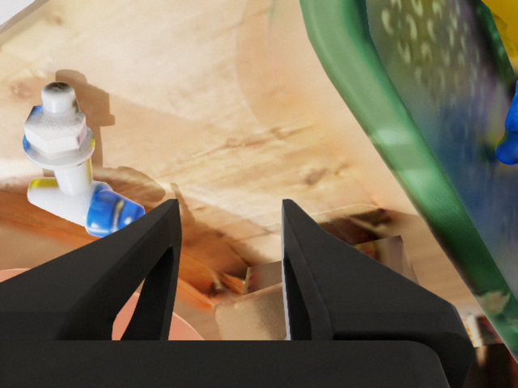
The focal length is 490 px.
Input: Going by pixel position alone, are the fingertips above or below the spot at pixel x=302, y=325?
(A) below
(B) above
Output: B
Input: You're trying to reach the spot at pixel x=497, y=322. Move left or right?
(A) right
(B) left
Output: A
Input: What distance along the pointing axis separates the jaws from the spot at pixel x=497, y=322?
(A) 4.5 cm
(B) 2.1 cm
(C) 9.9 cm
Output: B
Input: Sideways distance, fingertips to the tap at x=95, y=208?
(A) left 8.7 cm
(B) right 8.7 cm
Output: A
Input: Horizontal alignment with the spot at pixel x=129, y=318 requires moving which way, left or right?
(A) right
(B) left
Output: B
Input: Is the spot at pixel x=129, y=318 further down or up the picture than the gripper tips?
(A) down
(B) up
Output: A
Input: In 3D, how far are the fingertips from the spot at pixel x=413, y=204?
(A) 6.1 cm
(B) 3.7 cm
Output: A
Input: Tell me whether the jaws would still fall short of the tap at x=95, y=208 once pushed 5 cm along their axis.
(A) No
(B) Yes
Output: B
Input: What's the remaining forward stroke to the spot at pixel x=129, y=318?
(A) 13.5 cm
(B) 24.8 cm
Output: A
